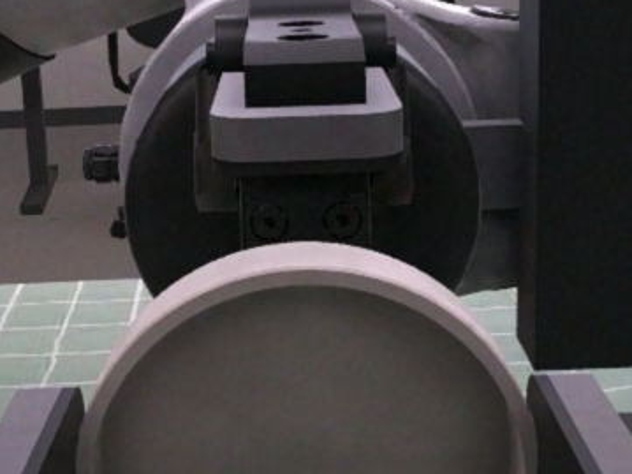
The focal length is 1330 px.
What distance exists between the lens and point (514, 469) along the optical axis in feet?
0.513

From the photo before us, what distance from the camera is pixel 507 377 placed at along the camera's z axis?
0.480 feet

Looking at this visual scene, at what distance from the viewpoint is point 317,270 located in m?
0.142

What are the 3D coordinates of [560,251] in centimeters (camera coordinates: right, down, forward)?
(5.5, 0.3, 30.1)

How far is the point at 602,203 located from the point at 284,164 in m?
0.164

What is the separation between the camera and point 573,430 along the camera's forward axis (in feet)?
0.440

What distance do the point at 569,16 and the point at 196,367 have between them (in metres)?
0.162

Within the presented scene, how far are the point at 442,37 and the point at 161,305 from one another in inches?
7.25

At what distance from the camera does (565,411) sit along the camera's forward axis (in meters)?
0.139

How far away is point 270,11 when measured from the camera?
18.2 cm

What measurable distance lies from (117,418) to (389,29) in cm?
17.6

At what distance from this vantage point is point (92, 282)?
86.0 centimetres

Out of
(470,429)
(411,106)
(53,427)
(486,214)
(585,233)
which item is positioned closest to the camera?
(53,427)

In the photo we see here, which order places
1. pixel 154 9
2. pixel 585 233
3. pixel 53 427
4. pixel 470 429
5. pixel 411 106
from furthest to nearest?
1. pixel 154 9
2. pixel 585 233
3. pixel 411 106
4. pixel 470 429
5. pixel 53 427

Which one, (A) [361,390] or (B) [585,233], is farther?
(B) [585,233]

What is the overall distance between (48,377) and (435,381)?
0.559 meters

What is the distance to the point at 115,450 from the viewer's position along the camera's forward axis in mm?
158

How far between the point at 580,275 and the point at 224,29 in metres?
0.143

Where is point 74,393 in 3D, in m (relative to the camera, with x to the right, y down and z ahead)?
(-0.027, 0.018, 0.148)

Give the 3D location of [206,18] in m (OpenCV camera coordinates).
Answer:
(-0.026, -0.051, 0.311)

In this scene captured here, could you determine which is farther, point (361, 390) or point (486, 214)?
point (486, 214)

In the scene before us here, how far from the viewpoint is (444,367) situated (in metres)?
0.156
